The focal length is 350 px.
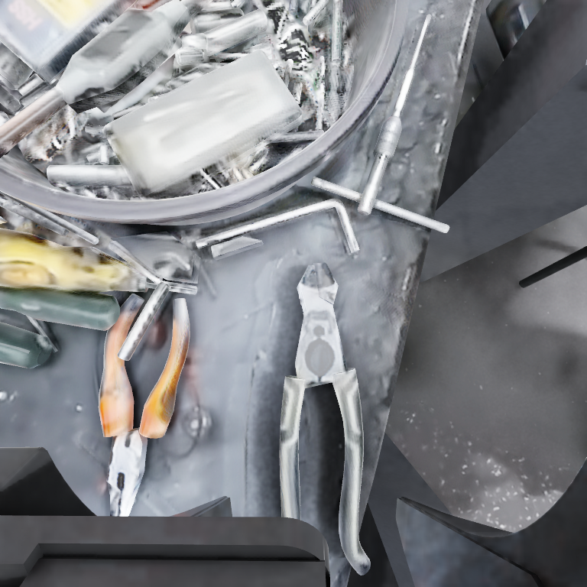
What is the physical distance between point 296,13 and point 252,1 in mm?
30

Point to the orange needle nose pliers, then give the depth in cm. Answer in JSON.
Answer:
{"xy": [121, 504], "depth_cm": 22.0}

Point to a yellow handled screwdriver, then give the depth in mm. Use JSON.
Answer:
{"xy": [33, 259], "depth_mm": 199}

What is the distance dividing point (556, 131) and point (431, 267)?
542mm

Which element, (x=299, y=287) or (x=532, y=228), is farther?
(x=532, y=228)

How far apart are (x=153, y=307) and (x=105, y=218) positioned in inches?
2.80

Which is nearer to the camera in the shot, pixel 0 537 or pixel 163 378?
pixel 0 537

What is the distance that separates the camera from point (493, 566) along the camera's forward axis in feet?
0.232

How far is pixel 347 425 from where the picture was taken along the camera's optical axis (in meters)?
0.213

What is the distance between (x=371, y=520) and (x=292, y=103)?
0.488 meters

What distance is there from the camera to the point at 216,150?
19.7 cm

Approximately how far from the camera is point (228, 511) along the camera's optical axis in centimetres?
14.0

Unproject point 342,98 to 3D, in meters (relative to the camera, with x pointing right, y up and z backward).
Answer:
(0.033, 0.130, -0.235)

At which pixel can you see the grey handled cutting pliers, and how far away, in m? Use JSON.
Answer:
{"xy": [325, 367], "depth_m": 0.218}

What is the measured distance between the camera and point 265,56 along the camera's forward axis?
204 mm

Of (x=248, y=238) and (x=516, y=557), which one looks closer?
(x=516, y=557)

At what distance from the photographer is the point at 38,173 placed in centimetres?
21.2

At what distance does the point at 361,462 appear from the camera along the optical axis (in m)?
0.211

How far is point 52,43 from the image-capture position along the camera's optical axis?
18.2cm

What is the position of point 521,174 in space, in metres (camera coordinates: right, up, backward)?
(0.257, 0.134, -0.398)
